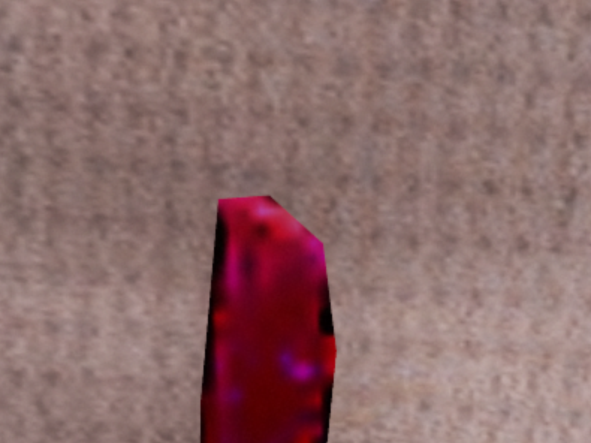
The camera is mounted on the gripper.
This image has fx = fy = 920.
**Question:** Estimate the distance between the camera and point (141, 228). Reply in plain English.
**Answer:** Maybe 18.1 centimeters.

**Question:** Find the depth of point (350, 84). Reply in plain English.
**Answer:** Around 18.0 centimeters.

**Question:** how far away is point (57, 273) from the camera in this shot
Reply in plain English.
**Answer:** 18.2 centimeters.

**Question:** Depth of point (65, 174) from the viewer? Reply in plain English.
**Answer:** I'd say 17.8 centimeters.

